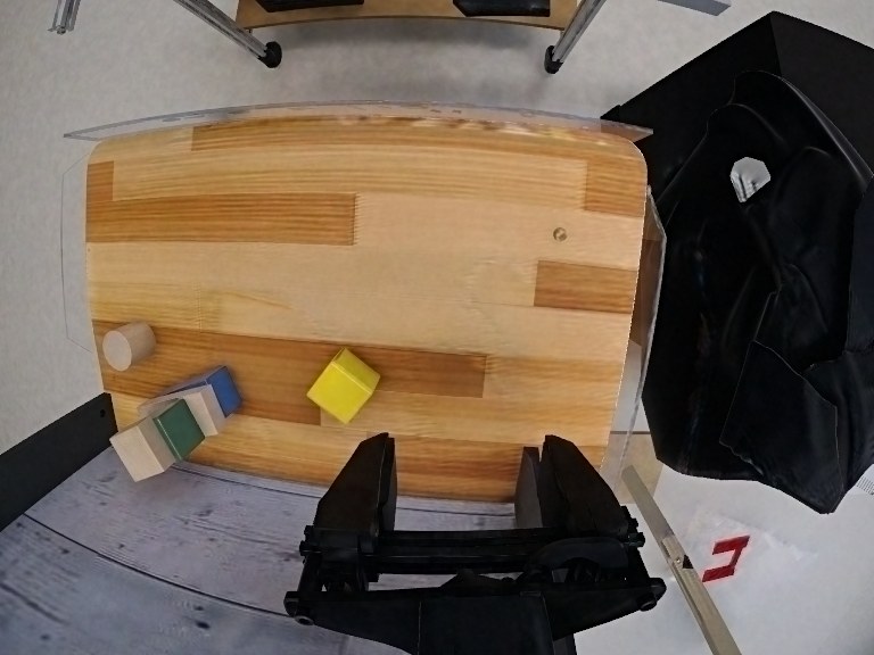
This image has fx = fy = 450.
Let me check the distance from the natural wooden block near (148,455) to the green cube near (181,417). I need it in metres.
0.035 metres
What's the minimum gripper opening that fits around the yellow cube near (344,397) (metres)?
0.030 metres
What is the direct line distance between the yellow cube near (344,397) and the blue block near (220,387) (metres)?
0.089 metres
